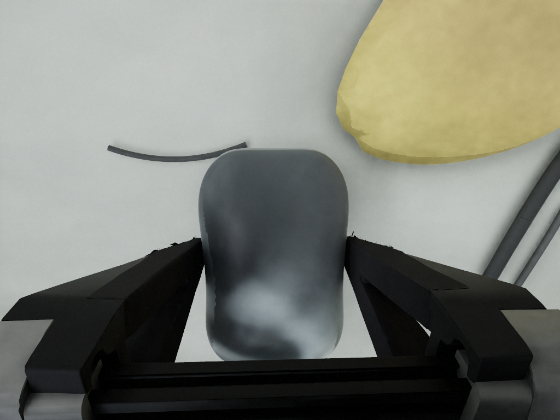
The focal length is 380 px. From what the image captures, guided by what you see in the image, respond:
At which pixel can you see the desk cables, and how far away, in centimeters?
(522, 221), 20.2 centimeters

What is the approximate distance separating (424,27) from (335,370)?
0.13m

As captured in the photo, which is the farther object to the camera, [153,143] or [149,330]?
[153,143]

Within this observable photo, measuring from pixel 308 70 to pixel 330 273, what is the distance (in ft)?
0.33

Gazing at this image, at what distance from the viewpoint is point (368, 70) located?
0.16 meters

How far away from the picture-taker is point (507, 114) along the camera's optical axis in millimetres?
155

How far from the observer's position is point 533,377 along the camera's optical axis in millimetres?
75

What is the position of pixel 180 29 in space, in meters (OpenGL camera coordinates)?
(-0.046, 0.084, -0.177)

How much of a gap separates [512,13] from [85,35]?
18.1 cm

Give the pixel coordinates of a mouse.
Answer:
(268, 205)

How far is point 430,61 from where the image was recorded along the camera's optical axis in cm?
15.1

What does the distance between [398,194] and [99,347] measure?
166 mm

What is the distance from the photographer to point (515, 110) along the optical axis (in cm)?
15.4

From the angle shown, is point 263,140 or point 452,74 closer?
point 452,74

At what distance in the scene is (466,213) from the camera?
209mm

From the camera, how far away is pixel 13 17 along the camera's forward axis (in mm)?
174

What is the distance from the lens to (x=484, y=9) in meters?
0.14

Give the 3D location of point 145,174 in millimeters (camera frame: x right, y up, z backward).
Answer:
(-70, 18, -198)

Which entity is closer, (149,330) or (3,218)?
(149,330)
